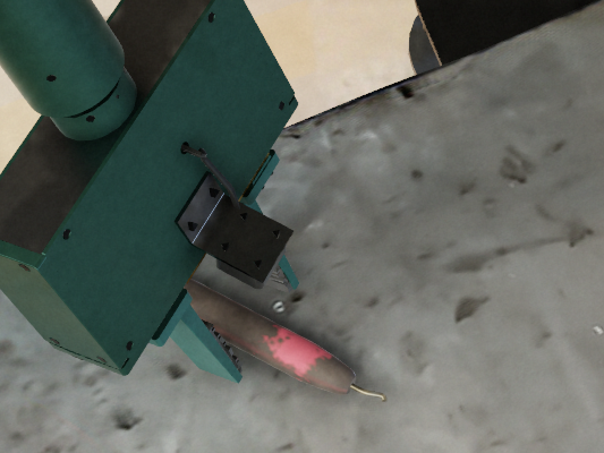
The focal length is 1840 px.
Q: How far is the surface at (64, 147) from me, looking through this camera?
A: It's roughly 0.738 meters from the lens.
Q: please estimate depth for the surface at (52, 184)
A: That's 0.729 meters.
Q: what depth is the surface at (159, 290) at
A: 0.777 meters from the camera.
